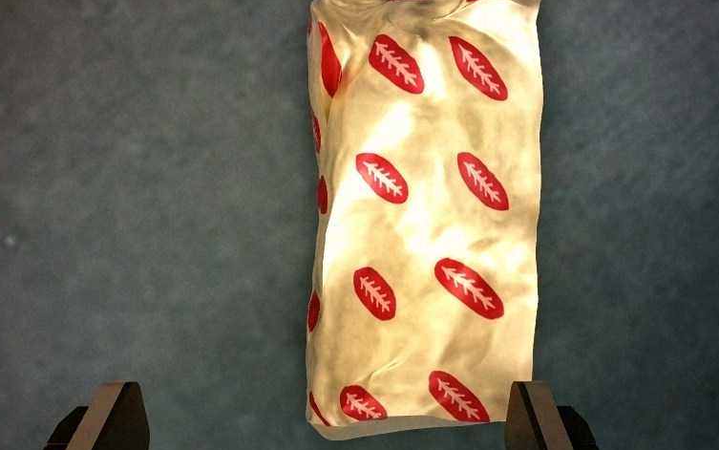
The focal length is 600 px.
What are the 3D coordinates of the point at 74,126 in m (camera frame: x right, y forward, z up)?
(-0.106, 0.223, 0.036)

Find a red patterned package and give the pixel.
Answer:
[414, 146]

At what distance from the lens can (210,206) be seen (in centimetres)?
22.3

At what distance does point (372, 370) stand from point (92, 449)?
81mm

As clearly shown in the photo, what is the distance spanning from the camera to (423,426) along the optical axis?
0.183 m

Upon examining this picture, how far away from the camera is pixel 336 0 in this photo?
8.18 inches

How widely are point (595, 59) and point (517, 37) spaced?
46 millimetres

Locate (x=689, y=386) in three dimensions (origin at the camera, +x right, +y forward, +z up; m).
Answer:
(0.122, 0.222, -0.059)

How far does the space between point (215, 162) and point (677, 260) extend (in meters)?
0.174

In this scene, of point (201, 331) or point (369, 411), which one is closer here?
point (369, 411)

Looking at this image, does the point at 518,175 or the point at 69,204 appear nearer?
the point at 518,175

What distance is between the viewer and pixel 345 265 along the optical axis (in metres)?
0.184

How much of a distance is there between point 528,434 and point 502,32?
127 millimetres

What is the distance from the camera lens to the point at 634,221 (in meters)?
0.222

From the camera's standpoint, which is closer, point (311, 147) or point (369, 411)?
point (369, 411)

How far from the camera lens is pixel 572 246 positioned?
0.222 metres

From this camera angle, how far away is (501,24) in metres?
0.194

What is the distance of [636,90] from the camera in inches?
8.76
